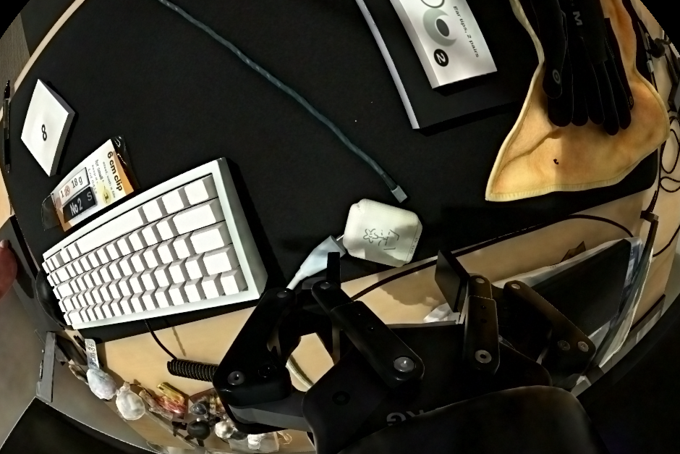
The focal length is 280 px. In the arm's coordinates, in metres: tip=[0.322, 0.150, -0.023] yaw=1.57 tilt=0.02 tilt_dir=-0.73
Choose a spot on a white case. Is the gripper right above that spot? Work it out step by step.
White case: at (383, 233)
Where the gripper would land: (380, 237)
Error right in the picture ~ 0.002 m
Error up in the picture ~ 0.003 m
Picture right, in the arm's axes = (cos(yaw), sin(yaw)) = (cos(1.57), sin(1.57)) = (0.001, 1.000)
Picture up, in the arm's axes = (-sin(yaw), cos(yaw)) = (-1.000, 0.001)
Move = error right * picture right + error up * picture up = 0.002 * (0.001, 1.000) + 0.003 * (-1.000, 0.001) = (-0.003, 0.002) m
New position = tip + move = (0.322, 0.150) + (-0.003, 0.002) = (0.319, 0.152) m
Length of the move = sqrt((-0.003)**2 + 0.002**2) = 0.004 m
Lined up (within 0.02 m)? 0.004 < 0.02, so yes
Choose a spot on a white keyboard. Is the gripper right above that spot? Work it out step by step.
White keyboard: at (199, 251)
Where the gripper would land: (380, 237)
Error right in the picture ~ -0.141 m
Error up in the picture ~ -0.004 m
Picture right, in the arm's axes = (cos(yaw), sin(yaw)) = (cos(1.57), sin(1.57)) = (0.001, 1.000)
Picture up, in the arm's axes = (-sin(yaw), cos(yaw)) = (-1.000, 0.001)
Move = error right * picture right + error up * picture up = -0.141 * (0.001, 1.000) + (-0.004) * (-1.000, 0.001) = (0.004, -0.141) m
New position = tip + move = (0.322, 0.150) + (0.004, -0.141) = (0.326, 0.009) m
Length of the move = sqrt(0.004**2 + (-0.141)**2) = 0.141 m
Lined up (within 0.02 m)? 0.141 >= 0.02, so no
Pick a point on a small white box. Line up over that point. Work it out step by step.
Small white box: at (453, 56)
Where the gripper would land: (380, 237)
Error right in the picture ~ 0.046 m
Error up in the picture ~ 0.134 m
Picture right, in the arm's axes = (cos(yaw), sin(yaw)) = (cos(1.57), sin(1.57)) = (0.001, 1.000)
Picture up, in the arm's axes = (-sin(yaw), cos(yaw)) = (-1.000, 0.001)
Move = error right * picture right + error up * picture up = 0.046 * (0.001, 1.000) + 0.134 * (-1.000, 0.001) = (-0.134, 0.046) m
New position = tip + move = (0.322, 0.150) + (-0.134, 0.046) = (0.188, 0.196) m
Length of the move = sqrt((-0.134)**2 + 0.046**2) = 0.142 m
Lined up already (within 0.02 m)? 0.142 >= 0.02, so no
